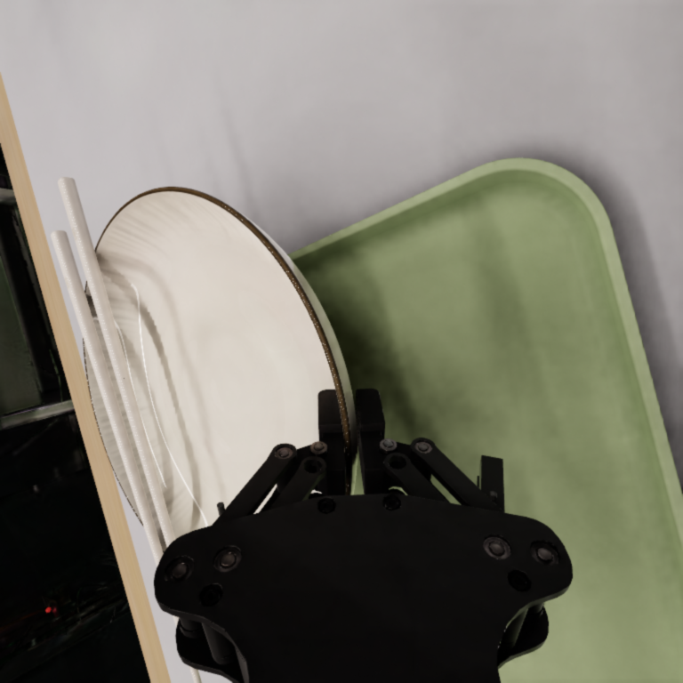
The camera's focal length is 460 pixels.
Q: In this picture, how far from the camera is pixel [682, 589]?
A: 6.2in
Q: Is the white chopstick at pixel [74, 202] at a shallower depth than pixel [369, 478]? (Y/N)
A: N
Q: How far does the white chopstick at pixel [74, 202] sit from pixel [34, 502]?
A: 66.7in
